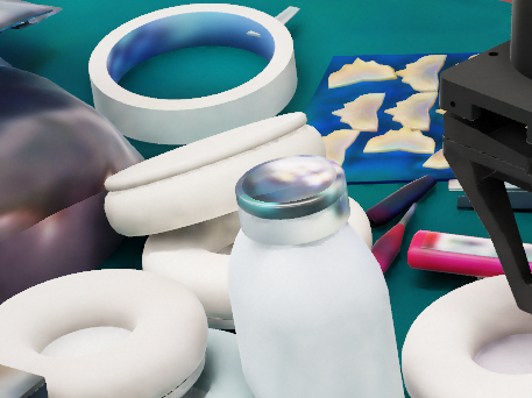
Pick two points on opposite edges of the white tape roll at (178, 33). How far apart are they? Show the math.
Physical span ≈ 9.3 cm
Edge pixels: (89, 73), (296, 73)
Span in pixels = 296 − 89 = 207 px
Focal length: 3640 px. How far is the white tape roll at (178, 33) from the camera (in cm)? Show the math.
Depth = focal length × physical span / span in pixels = 3640 × 9.3 / 207 = 163.5 cm
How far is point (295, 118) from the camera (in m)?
1.501
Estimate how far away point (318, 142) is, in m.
1.503
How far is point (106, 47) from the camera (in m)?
1.644
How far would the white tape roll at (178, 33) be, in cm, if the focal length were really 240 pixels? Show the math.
Depth = focal length × physical span / span in pixels = 240 × 9.3 / 207 = 10.8 cm
